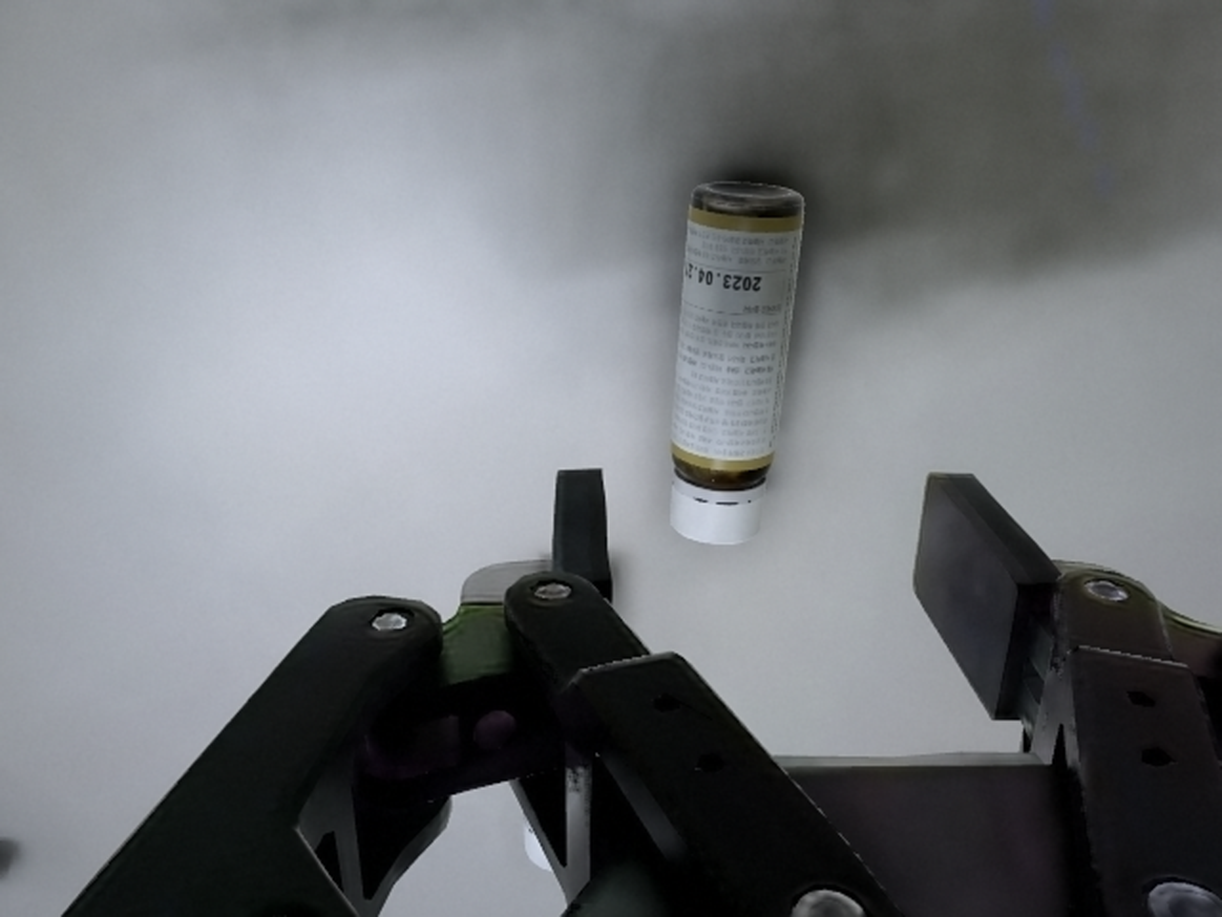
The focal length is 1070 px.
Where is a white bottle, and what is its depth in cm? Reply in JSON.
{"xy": [739, 342], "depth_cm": 22.4}
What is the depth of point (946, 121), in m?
0.231
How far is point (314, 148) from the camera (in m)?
0.229
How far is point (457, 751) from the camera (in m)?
0.123
